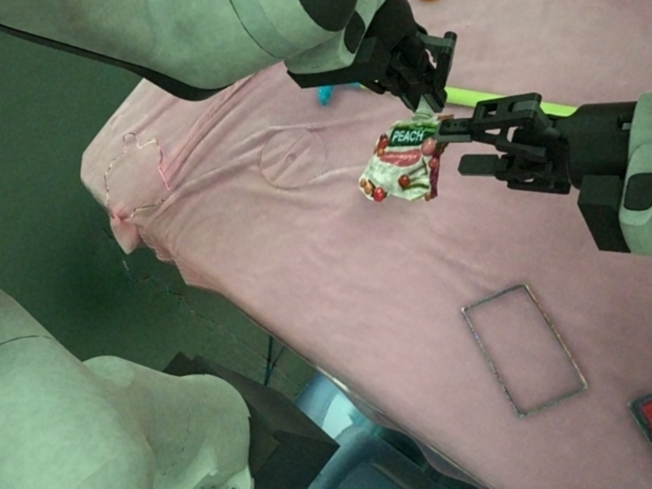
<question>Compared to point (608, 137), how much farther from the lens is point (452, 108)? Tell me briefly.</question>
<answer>Around 11.4in deeper.</answer>
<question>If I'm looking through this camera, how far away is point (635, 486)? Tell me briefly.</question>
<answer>The depth is 23.8in.</answer>
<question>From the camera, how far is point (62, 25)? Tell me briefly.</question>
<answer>I'd say 13.1in.</answer>
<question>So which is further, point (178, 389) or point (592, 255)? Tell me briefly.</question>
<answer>Point (592, 255), I'd say.</answer>
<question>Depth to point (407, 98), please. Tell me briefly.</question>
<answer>About 25.8in.</answer>
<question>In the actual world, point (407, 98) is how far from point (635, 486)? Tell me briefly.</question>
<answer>Around 17.6in.</answer>
